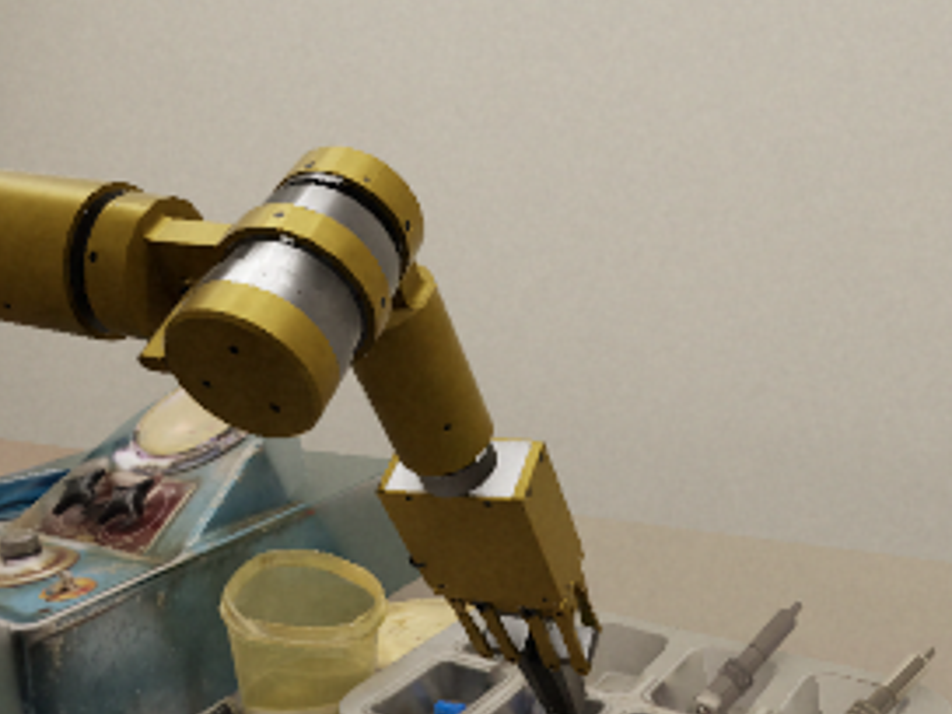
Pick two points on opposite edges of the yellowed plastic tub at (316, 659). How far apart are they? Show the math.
Actual span ≈ 10.8 cm
Edges: (231, 645), (377, 645)
Apparent span = 377 - 231 = 146 px
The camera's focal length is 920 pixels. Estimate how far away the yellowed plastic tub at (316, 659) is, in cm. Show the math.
Distance from the camera = focal length * actual span / apparent span = 920 * 10.8 / 146 = 68.1 cm
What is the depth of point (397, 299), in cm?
38.7
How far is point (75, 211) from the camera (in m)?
0.36
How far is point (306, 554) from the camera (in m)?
0.75
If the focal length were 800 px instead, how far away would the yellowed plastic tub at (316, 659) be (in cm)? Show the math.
Distance from the camera = focal length * actual span / apparent span = 800 * 10.8 / 146 = 59.2 cm
